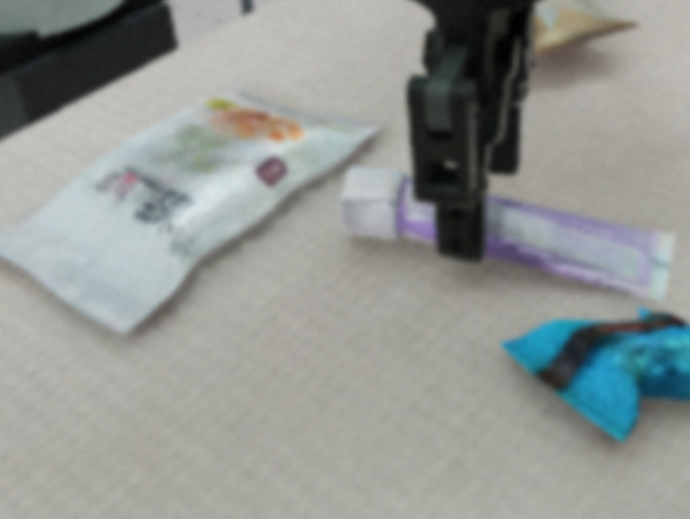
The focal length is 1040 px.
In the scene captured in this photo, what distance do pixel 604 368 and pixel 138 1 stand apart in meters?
0.52

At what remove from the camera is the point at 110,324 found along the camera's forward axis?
48.1 cm

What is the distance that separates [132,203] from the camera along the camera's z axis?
528 millimetres

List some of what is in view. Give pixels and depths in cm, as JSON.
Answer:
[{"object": "white snack bag", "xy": [163, 178], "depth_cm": 54.2}, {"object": "small blue snack wrapper", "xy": [588, 349], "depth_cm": 42.1}]

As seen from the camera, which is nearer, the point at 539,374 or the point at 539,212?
the point at 539,374

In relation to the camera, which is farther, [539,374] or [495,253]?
[495,253]

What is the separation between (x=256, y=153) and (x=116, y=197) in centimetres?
7.7

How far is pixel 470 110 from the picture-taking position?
399 millimetres

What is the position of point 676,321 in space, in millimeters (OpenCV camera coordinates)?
(137, 25, 425)

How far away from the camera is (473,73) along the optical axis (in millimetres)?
414

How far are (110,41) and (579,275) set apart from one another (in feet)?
1.43

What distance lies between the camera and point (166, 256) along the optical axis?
50.6 cm

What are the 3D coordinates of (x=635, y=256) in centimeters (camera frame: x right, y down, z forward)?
(13.9, -0.2, 49.2)

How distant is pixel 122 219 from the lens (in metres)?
0.53

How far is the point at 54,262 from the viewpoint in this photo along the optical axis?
52.4 cm

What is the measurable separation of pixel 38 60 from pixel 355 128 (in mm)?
266

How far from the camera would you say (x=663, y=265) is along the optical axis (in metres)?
0.49

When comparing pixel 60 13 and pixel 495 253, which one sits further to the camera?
pixel 60 13
